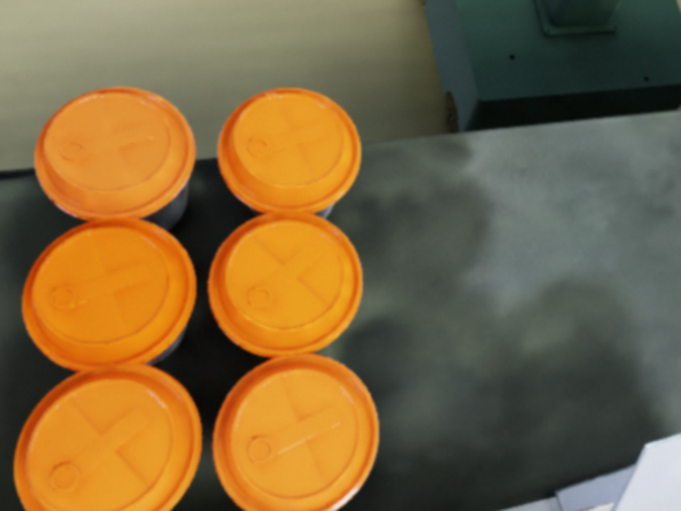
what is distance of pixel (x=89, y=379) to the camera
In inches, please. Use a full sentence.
The distance between the lens and pixel (x=89, y=379) is 17.8 inches.

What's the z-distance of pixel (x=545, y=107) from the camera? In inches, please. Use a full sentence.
The camera sees pixel (x=545, y=107) at a depth of 60.8 inches.

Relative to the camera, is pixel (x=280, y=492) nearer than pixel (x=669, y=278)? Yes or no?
Yes.

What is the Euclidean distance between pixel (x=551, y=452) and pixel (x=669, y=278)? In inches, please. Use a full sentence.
A string stretched from pixel (x=551, y=452) to pixel (x=669, y=278) would measure 6.8 inches.

